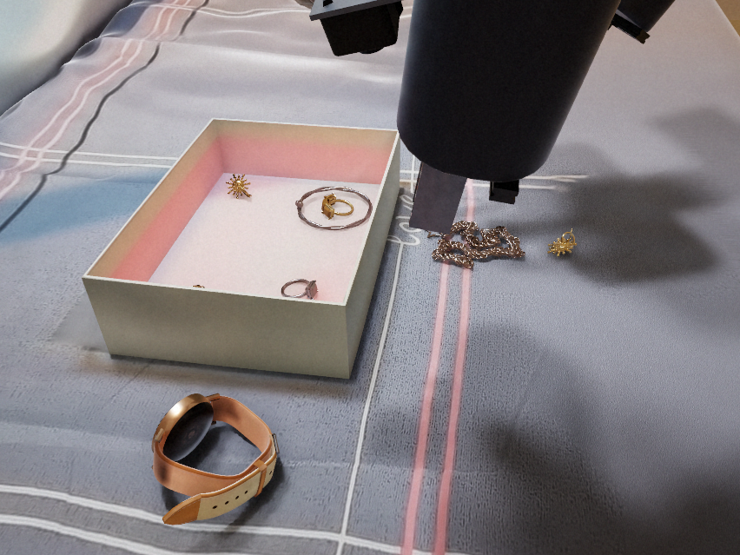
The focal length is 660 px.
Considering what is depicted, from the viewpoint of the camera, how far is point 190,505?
289 millimetres

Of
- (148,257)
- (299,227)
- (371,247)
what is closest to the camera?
(371,247)

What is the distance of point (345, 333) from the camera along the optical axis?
35.6 cm

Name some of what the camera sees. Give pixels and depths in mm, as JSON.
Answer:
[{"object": "watch", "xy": [170, 435], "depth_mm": 318}, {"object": "twisted bangle", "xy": [324, 188], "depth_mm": 512}]

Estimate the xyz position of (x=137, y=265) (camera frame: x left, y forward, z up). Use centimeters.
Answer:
(14.9, 42.3, 0.8)

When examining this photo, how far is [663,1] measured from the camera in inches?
12.65

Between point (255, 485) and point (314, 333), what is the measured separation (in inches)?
3.37

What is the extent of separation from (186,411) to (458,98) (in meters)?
0.226

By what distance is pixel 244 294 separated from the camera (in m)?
0.351

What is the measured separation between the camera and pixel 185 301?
363 millimetres

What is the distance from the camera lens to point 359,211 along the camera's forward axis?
0.497 metres

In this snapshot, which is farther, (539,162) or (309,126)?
(309,126)

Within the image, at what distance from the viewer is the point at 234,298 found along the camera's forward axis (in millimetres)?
354

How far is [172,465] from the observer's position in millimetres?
301

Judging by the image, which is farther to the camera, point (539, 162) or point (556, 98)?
point (539, 162)

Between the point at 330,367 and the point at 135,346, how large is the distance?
11.9 cm

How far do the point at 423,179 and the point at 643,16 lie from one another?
15.3cm

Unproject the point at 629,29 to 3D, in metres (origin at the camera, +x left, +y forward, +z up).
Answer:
(-0.133, 0.336, 0.127)
